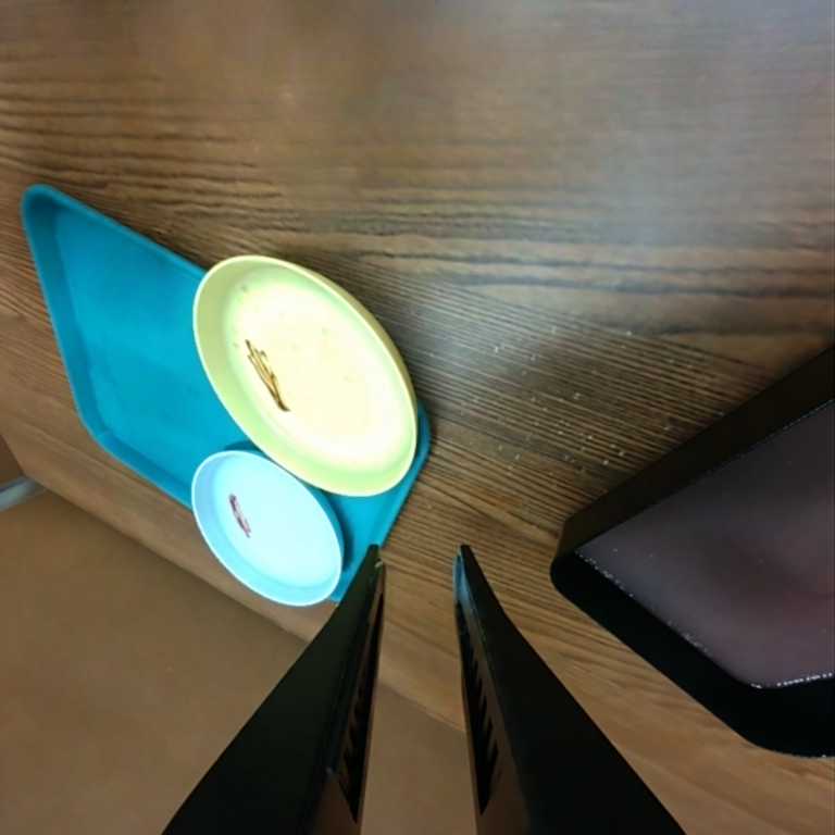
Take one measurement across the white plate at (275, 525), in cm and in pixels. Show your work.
True span ≈ 18.5 cm
Opposite edges: (193, 478), (340, 574)
Apparent span = √((340 − 193)² + (574 − 478)²) = 176 px
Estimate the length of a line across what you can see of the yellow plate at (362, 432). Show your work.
True span ≈ 18.3 cm
Opposite edges: (207, 273), (406, 471)
Apparent span = √((406 − 207)² + (471 − 273)²) = 281 px
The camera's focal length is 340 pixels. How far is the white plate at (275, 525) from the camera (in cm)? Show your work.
Depth = focal length × true span / apparent span = 340 × 18.5 / 176 = 35.7 cm
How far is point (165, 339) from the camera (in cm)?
31.6
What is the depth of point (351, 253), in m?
0.215
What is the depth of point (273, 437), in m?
0.304
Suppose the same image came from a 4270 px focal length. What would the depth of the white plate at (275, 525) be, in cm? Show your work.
Depth = focal length × true span / apparent span = 4270 × 18.5 / 176 = 448.8 cm
